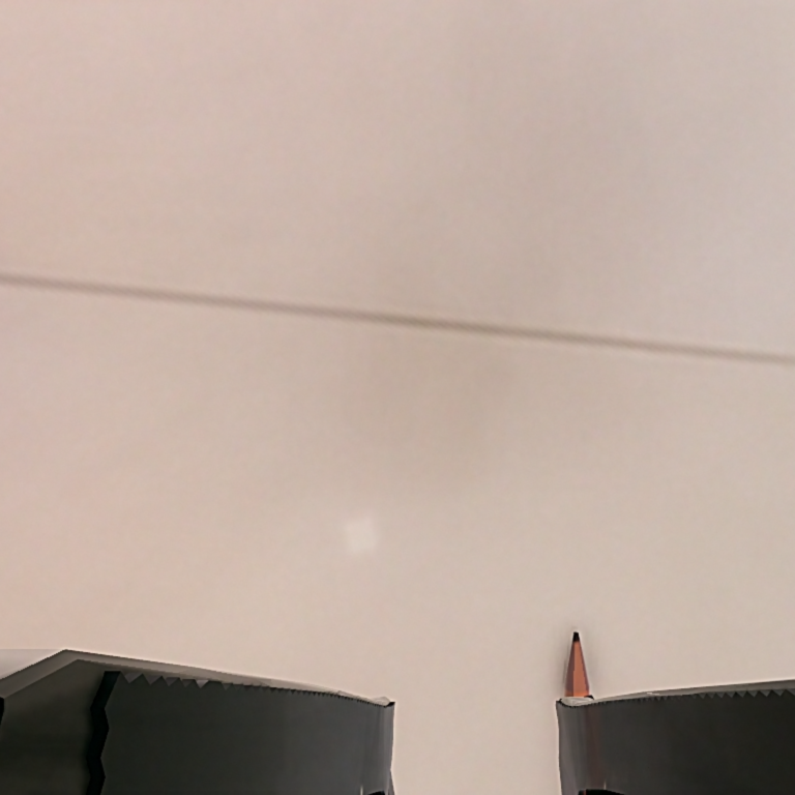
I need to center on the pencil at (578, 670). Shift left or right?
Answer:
right
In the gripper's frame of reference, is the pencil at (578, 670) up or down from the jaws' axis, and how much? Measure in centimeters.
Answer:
2.2 cm down
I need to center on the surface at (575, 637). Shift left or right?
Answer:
right
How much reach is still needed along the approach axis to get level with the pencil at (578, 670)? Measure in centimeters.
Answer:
10.8 cm
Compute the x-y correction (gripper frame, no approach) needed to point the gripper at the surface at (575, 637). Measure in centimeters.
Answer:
3.6 cm right; 1.2 cm down
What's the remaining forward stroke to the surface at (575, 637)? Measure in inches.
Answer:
4.3 in
